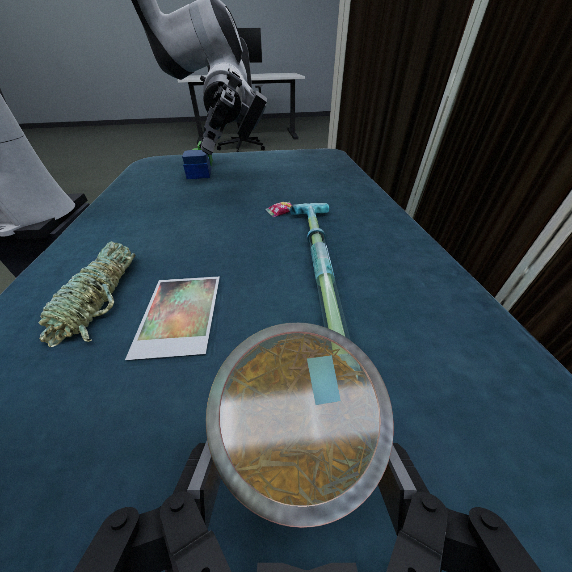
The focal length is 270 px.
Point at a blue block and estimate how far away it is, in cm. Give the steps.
Location: (192, 161)
Edge pixels: (194, 150), (198, 178)
Span in the image = sqrt((198 - 194)^2 + (178 - 150)^2) = 28 px
True span: about 7.8 cm
Distance = focal length * true span / span in the image = 270 * 7.8 / 28 = 75.2 cm
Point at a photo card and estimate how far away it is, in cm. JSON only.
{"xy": [173, 320], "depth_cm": 34.4}
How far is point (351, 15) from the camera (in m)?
0.982
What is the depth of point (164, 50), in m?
0.543
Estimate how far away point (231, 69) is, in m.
0.468
